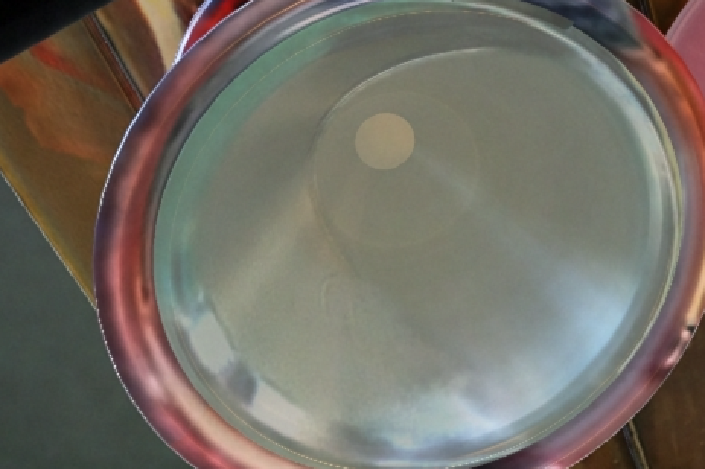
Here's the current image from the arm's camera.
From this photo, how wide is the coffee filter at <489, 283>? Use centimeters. Approx. 10.0 centimeters
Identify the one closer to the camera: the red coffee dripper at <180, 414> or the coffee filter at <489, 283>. The red coffee dripper
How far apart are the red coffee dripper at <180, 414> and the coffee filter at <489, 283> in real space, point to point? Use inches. Approx. 3.0 inches
